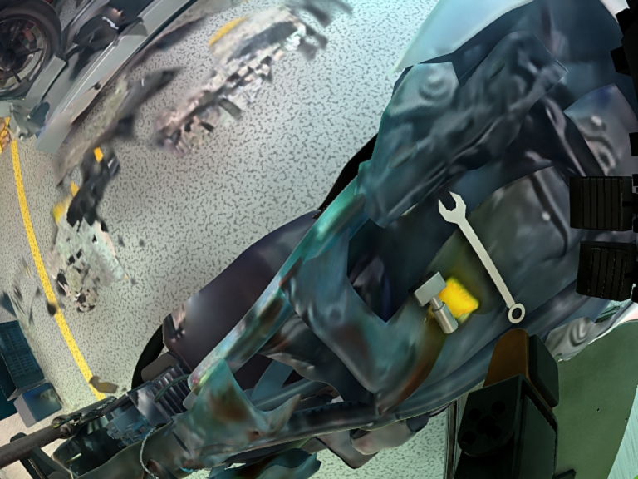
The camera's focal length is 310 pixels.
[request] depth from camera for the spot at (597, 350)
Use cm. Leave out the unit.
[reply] 43.8
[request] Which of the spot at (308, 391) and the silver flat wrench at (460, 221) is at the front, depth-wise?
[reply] silver flat wrench at (460, 221)
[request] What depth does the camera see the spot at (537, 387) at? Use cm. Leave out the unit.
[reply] 7.2
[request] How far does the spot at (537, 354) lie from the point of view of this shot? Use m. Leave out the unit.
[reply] 0.078
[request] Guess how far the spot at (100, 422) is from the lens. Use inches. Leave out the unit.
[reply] 19.9
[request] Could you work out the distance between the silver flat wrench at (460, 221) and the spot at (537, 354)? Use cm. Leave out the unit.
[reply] 12.6
